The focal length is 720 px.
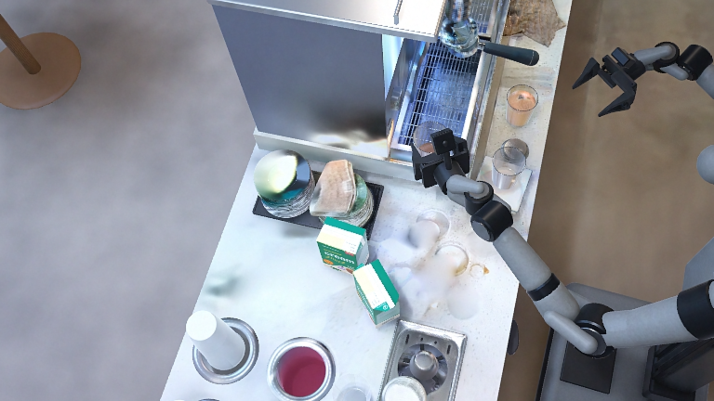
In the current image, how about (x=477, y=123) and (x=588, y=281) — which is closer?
(x=477, y=123)

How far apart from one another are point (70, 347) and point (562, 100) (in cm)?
207.0

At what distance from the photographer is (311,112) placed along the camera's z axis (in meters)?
1.602

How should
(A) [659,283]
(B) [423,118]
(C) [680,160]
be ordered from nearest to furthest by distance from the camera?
(B) [423,118] → (A) [659,283] → (C) [680,160]

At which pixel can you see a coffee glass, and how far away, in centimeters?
(516, 97), 179.7 centimeters

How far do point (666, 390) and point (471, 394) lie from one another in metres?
0.844

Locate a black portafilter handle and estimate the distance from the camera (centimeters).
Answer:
(523, 56), 159.1 centimeters

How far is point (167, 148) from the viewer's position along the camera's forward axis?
289.0cm

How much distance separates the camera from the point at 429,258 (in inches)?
67.38

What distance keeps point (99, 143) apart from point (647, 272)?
2151mm

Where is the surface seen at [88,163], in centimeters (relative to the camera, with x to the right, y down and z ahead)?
(-106.8, -14.6, 288.4)

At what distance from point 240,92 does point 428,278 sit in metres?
1.576

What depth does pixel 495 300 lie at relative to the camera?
5.440ft

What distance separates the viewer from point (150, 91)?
3014 millimetres

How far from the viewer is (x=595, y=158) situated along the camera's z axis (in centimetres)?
275.0

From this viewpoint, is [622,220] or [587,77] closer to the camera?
[587,77]

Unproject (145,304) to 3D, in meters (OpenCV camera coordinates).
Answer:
(-0.764, 0.378, 2.617)

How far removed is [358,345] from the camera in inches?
64.32

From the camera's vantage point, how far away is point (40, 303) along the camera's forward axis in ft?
8.677
